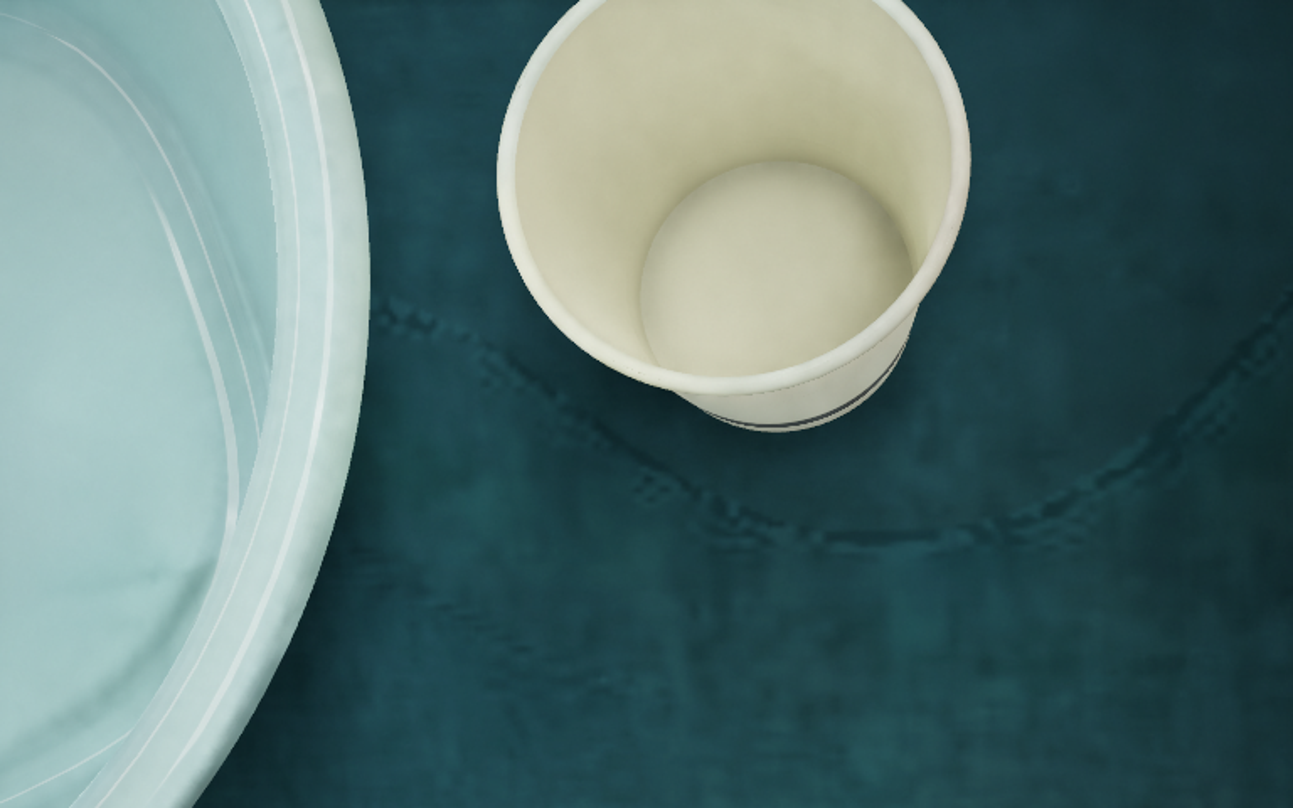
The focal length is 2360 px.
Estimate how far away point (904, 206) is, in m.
0.43
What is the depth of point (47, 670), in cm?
45.4
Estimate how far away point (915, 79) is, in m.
0.38
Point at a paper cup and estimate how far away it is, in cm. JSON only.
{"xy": [716, 127], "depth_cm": 43.5}
